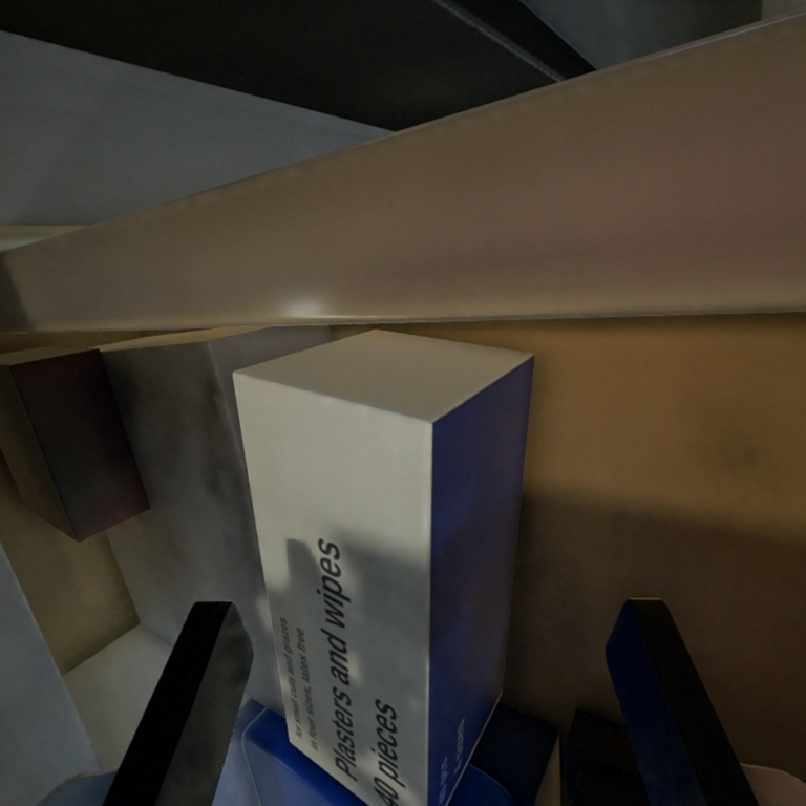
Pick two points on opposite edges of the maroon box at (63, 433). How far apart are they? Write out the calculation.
True span ≈ 7.0 cm
Opposite edges: (29, 349), (104, 530)
Span in the image = √((104 − 29)² + (530 − 349)²) = 196 px
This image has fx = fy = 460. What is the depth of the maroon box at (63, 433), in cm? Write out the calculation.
Distance from the camera = focal length × true span / span in the image = 460 × 7.0 / 196 = 16.4 cm
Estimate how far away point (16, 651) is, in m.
0.100
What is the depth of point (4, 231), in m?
0.101
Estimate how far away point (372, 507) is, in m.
0.096
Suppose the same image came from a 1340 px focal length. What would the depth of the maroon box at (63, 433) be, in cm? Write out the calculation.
Distance from the camera = focal length × true span / span in the image = 1340 × 7.0 / 196 = 47.9 cm
